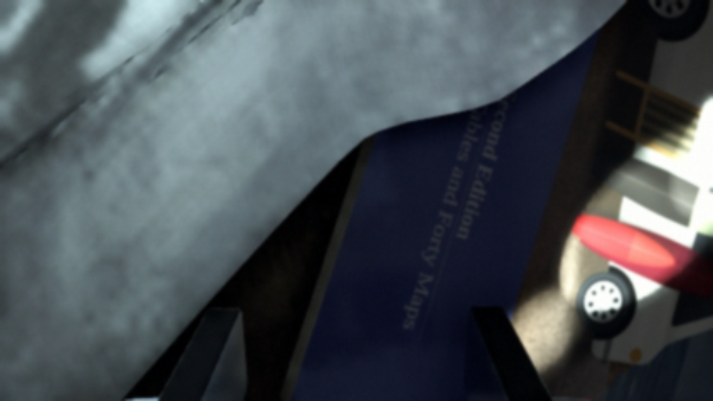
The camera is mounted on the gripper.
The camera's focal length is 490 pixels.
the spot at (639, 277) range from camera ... 14.4 cm
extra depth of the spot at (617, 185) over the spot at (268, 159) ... 3.4 cm
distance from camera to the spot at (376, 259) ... 12.1 cm
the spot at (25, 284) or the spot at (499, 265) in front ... the spot at (25, 284)
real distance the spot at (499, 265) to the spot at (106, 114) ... 10.0 cm
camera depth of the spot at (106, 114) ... 9.9 cm
